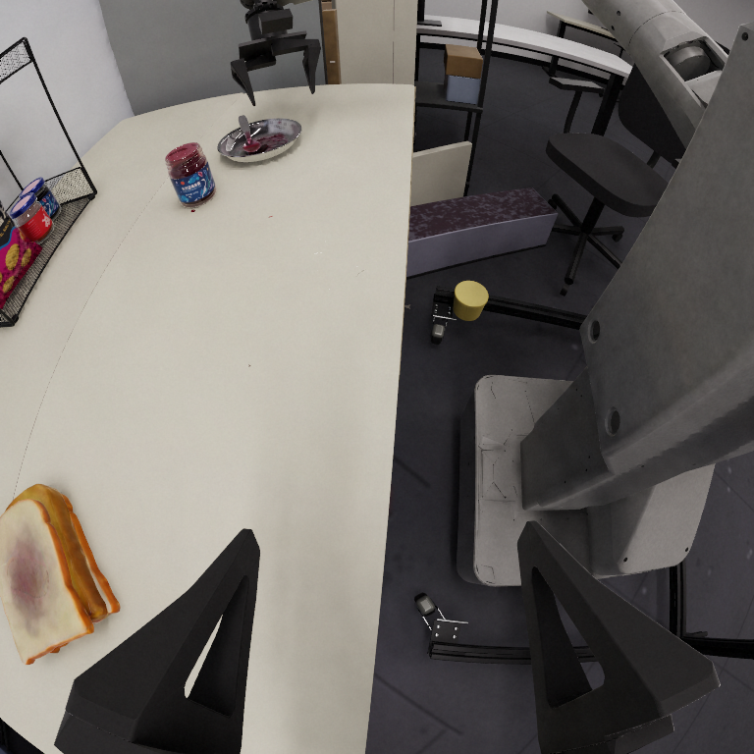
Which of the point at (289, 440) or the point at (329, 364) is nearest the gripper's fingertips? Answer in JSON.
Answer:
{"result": "point at (289, 440)"}
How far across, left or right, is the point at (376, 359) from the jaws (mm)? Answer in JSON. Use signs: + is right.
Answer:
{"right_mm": -5}
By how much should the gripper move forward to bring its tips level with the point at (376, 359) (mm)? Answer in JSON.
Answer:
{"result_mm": 226}
